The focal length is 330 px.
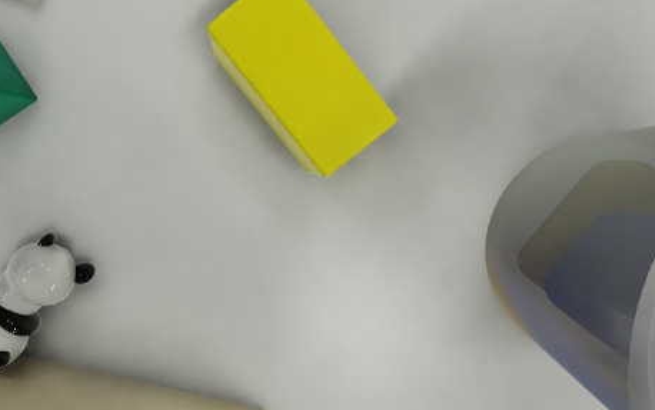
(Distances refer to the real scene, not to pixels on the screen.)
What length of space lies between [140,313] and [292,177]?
0.08 m

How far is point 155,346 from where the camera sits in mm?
130

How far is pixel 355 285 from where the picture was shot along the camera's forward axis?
0.14 metres

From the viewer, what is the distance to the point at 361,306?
0.483 ft

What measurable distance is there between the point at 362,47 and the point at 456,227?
8.1 centimetres

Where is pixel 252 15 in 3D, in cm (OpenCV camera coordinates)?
(-2.3, -5.7, 9.0)

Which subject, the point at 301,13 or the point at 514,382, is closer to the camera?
the point at 301,13

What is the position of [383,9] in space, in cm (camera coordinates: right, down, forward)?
(1.9, -7.6, 12.7)

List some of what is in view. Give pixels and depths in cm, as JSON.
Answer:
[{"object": "yellow block", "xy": [283, 33], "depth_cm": 9.3}]

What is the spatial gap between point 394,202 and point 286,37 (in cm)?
7.7

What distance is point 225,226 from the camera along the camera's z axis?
128 mm

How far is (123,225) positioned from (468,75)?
14.8 cm

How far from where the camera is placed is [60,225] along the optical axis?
11.2 centimetres

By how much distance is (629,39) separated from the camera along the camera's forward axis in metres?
0.15

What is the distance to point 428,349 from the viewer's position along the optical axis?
6.18 inches

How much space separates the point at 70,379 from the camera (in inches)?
4.63

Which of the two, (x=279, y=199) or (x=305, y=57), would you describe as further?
(x=279, y=199)
